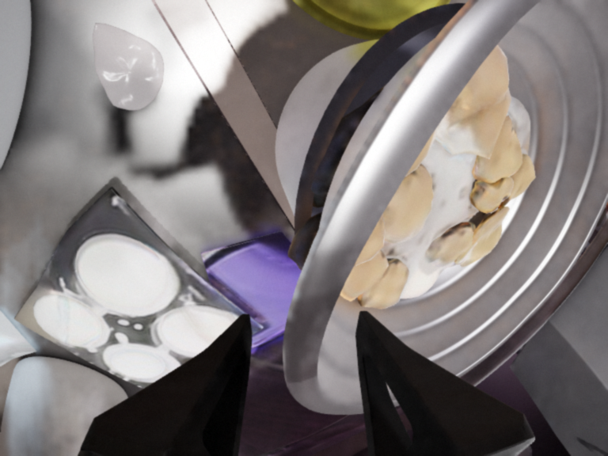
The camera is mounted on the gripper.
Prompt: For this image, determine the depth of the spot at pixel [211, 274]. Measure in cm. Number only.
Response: 36.5

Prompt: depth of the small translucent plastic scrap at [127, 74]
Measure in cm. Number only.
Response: 19.7

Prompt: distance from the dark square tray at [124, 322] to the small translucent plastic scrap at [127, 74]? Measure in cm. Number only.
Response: 30.8

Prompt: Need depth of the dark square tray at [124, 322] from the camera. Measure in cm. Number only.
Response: 32.5

